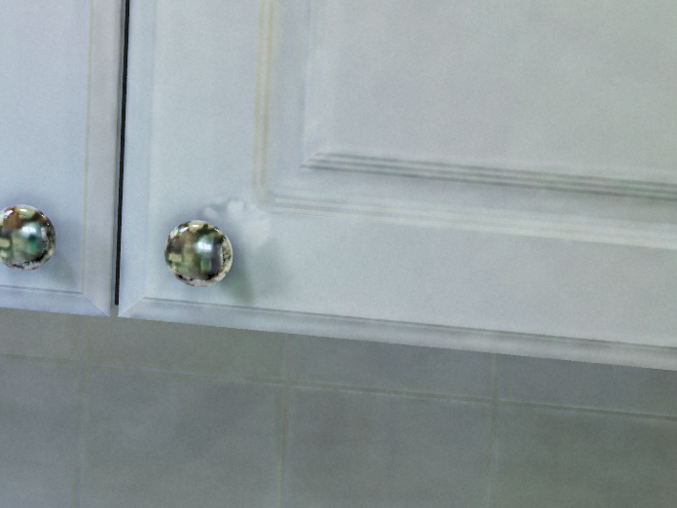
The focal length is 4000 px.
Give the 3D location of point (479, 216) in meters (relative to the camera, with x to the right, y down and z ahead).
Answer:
(0.062, -0.017, 1.778)

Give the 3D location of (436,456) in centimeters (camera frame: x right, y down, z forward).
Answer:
(5.2, 10.8, 214.2)

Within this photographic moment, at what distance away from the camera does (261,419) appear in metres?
2.15

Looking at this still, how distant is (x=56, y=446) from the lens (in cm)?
216.9

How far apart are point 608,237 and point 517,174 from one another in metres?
0.05

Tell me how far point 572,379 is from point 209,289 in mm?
367

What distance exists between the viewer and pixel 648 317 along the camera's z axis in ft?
5.84

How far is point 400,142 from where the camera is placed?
1.77 meters

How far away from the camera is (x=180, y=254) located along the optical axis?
5.823ft

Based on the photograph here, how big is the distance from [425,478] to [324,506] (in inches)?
2.28

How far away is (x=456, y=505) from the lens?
2.15 meters

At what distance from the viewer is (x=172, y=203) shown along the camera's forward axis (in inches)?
70.59

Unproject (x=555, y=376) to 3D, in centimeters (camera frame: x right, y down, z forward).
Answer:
(11.5, 6.5, 211.9)

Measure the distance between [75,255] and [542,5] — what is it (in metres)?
0.24

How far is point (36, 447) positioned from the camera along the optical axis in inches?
85.46

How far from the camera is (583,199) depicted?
69.70 inches
